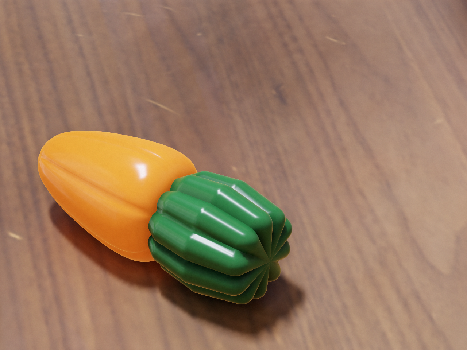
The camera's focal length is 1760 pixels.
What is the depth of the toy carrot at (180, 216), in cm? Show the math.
Real span ~ 9.2 cm
Edges: (42, 147), (280, 267)
Span in pixels = sqrt((280 - 42)**2 + (267 - 147)**2) = 267 px
Depth = focal length * real span / span in pixels = 1760 * 9.2 / 267 = 60.6 cm
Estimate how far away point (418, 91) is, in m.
0.688
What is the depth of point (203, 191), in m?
0.560
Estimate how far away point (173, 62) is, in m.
0.693
